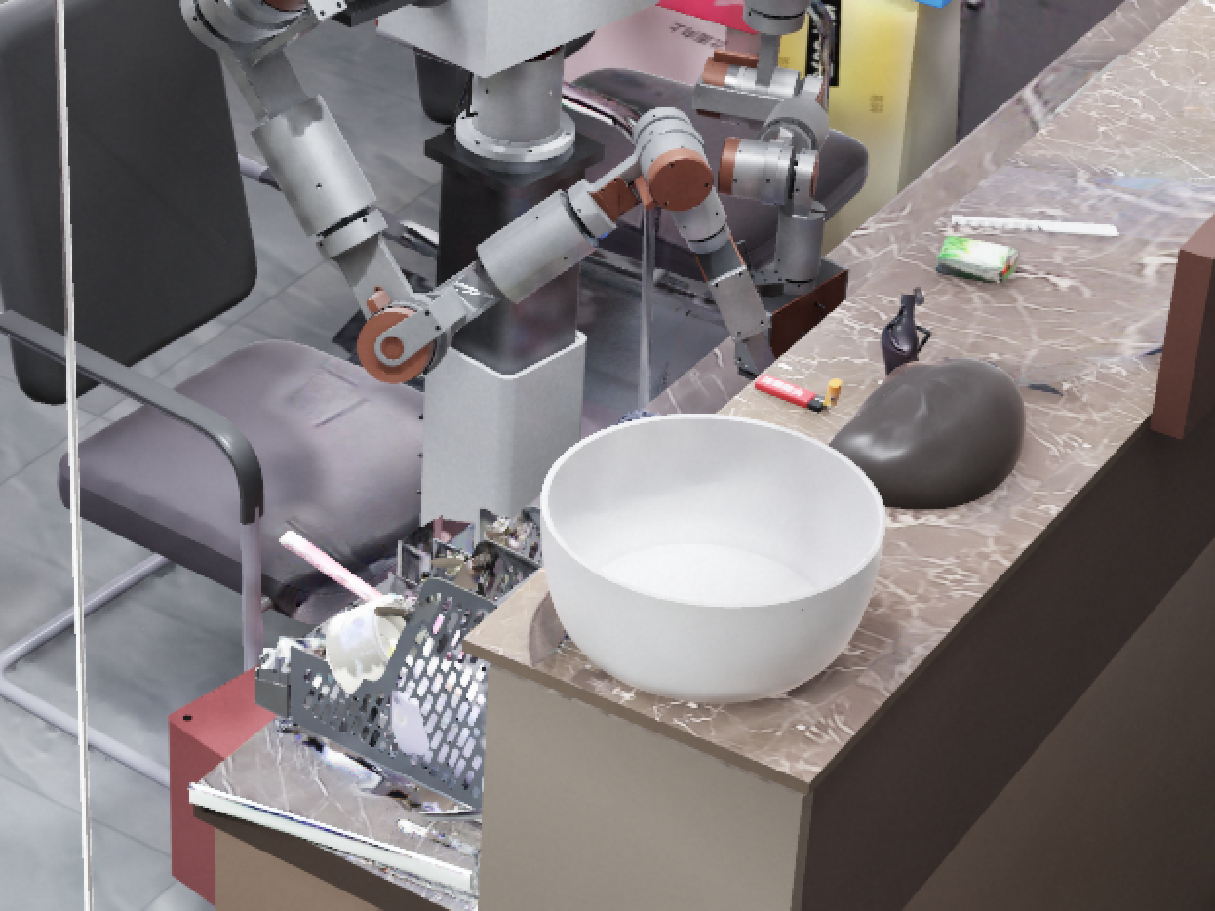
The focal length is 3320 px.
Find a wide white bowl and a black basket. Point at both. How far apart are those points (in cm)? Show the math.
Wide white bowl: pixel (667, 514), depth ≈ 314.8 cm
Black basket: pixel (279, 691), depth ≈ 342.5 cm
Difference in the image plane ≈ 43.2 cm
Depth difference = 342.5 − 314.8 = 27.7 cm
Distance = √(difference in the image plane² + depth difference²) = √(43.2² + 27.7²) = 51.3 cm
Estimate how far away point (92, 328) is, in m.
4.48
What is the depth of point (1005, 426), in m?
3.29
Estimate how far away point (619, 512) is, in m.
3.13
